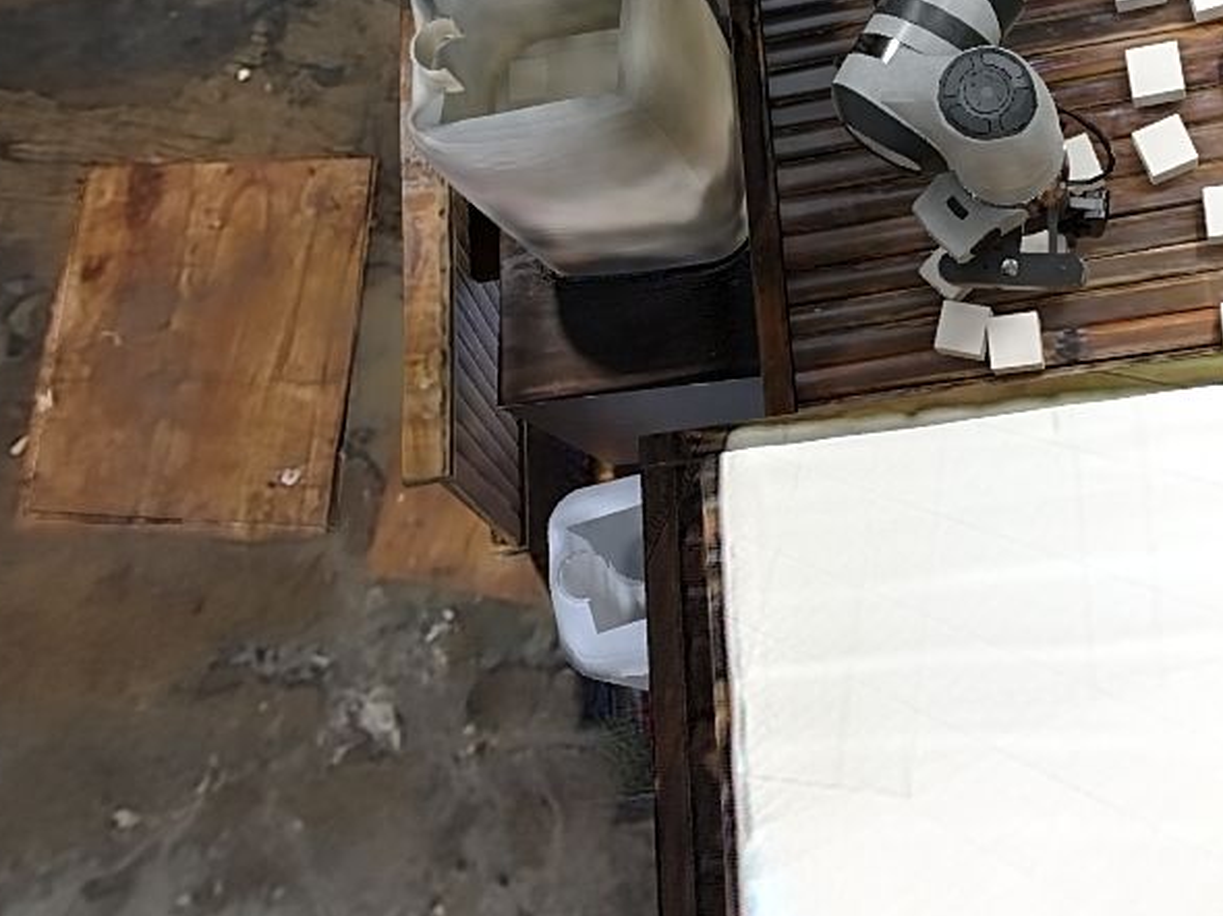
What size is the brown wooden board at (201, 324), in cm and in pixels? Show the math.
Actual size ≈ 57.2 cm
Edge pixels: (181, 517), (220, 157)
Size in the image = sqrt((220 - 181)^2 + (517 - 157)^2) = 362 px
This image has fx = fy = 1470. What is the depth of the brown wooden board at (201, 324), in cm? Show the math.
Distance = focal length * actual size / size in the image = 1470 * 57.2 / 362 = 232.3 cm
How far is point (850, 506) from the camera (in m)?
0.950
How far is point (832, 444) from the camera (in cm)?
96.4
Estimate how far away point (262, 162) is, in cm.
232.0
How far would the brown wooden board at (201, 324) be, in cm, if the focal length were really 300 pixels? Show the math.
Distance = focal length * actual size / size in the image = 300 * 57.2 / 362 = 47.4 cm
